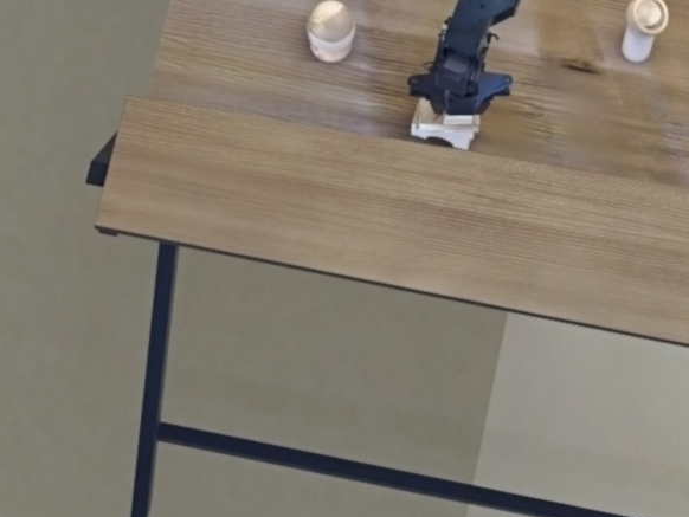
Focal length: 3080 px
The distance between the lens and the surface at x=683, y=152 is 314 cm.
The surface at x=457, y=150 appears at a camera distance of 300 cm.
In this image, the depth of the surface at x=321, y=162 is roughly 300 cm.
The surface at x=340, y=161 sits 300 cm from the camera.
The straight-line distance between the surface at x=321, y=162 and the surface at x=397, y=125 is 18 cm.
The surface at x=570, y=293 lies at roughly 296 cm from the camera.
